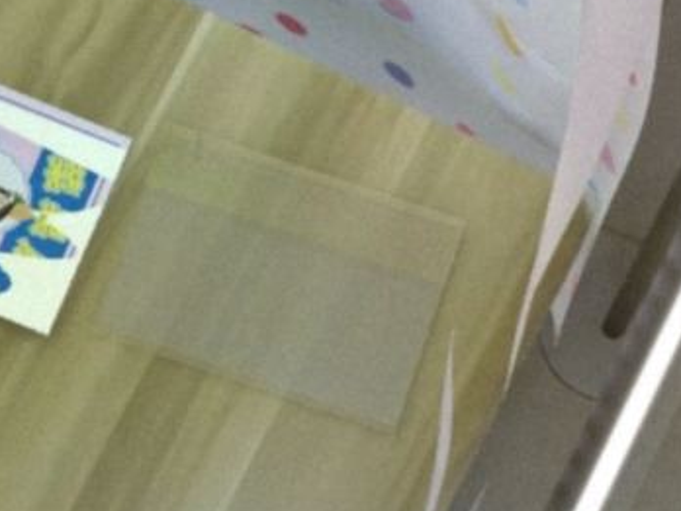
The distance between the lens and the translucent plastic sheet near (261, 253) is 1.8 metres.
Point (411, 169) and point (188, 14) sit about 0.2 metres from each other.
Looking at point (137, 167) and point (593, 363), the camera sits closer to point (137, 167).
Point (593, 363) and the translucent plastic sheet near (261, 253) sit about 0.8 metres from each other.
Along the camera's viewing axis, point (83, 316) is 1.8 metres out.
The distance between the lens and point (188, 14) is 1.8 metres.
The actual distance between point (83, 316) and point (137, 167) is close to 0.1 metres.
